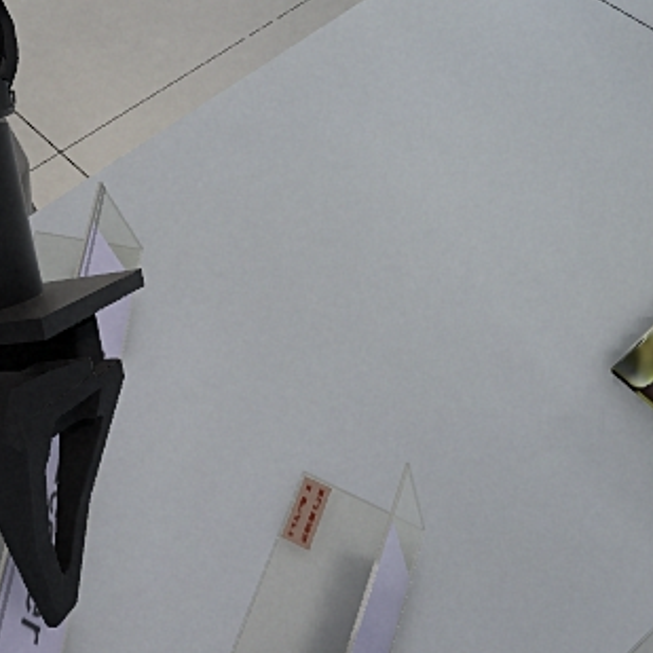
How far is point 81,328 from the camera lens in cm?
25.7

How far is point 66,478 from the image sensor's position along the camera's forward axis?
0.268 meters

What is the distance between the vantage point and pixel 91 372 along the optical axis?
0.253m

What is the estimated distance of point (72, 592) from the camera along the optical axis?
0.877ft

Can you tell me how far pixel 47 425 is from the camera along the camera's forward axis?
0.225 metres
